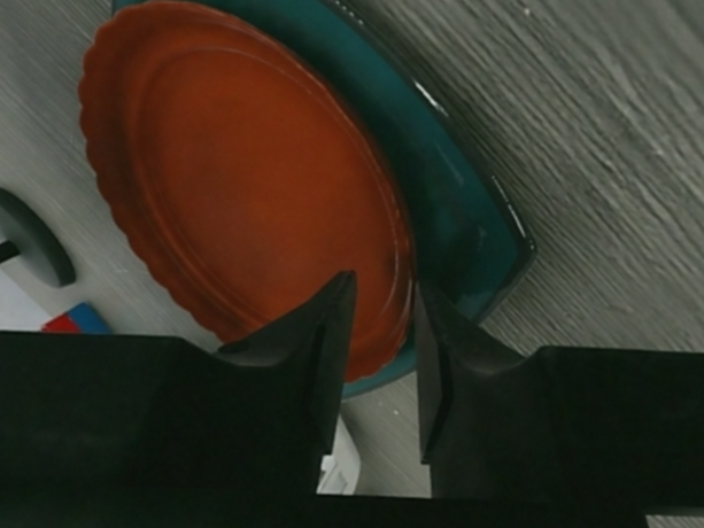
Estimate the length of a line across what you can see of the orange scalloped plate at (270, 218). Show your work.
Physical size ≈ 16.8 cm
Edge pixels: (102, 25), (397, 352)
Size in pixels = √((397 − 102)² + (352 − 25)²) = 440 px
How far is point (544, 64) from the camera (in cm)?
11.6
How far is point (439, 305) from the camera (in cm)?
11.5
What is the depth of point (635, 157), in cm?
11.7
